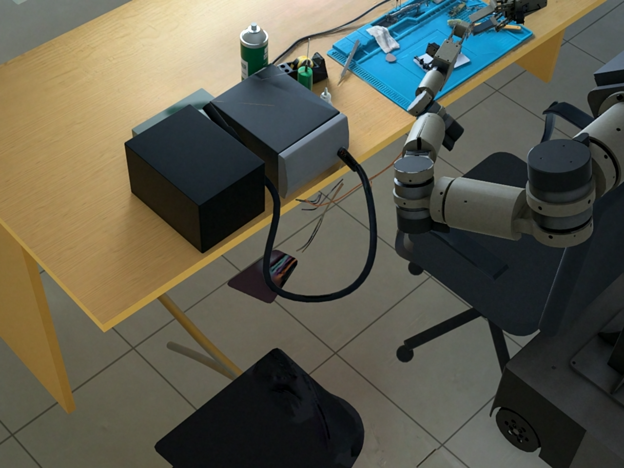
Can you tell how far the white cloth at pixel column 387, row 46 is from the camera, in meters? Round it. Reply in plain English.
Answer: The camera is 2.6 m from the white cloth at pixel column 387, row 46.
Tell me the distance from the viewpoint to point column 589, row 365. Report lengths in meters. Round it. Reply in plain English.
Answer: 2.6 m or so.
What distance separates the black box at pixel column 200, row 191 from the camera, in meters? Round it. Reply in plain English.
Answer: Its depth is about 2.1 m.
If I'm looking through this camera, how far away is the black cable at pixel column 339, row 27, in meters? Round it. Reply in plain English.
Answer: The black cable at pixel column 339, row 27 sits about 2.6 m away.
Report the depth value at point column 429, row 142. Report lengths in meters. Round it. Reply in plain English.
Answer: Somewhere near 2.0 m.
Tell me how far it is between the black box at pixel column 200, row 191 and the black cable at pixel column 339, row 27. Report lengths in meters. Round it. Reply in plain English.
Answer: ~0.8 m
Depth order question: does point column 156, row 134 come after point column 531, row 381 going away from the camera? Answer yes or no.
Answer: no
